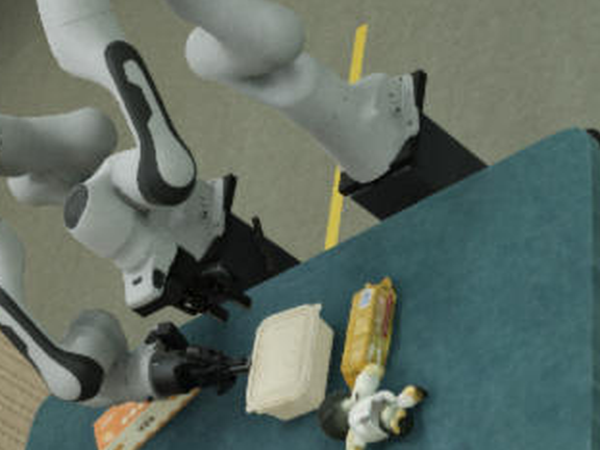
(1) How far off is the surface at <375, 104> from whoever took this picture (metres)? Round it. Leave out the unit.
Solution: 2.8
(2) Would the gold biscuit packet at <366, 314> be more than 1.5 meters from the camera in this shot?
Solution: Yes.
(3) Which lies at the greater depth: the surface at <162, 149> or the surface at <374, 206>?
Solution: surface at <374, 206>
(4) Would you say the beige rectangular container lid at <281, 372> is behind the surface at <200, 204>, depth-wise, from the camera's view?
Solution: No.
(5) Tell me how far into the scene the surface at <495, 233> sits, measured from the camera. (in metres) Round it. Leave out the unit.
Solution: 2.5
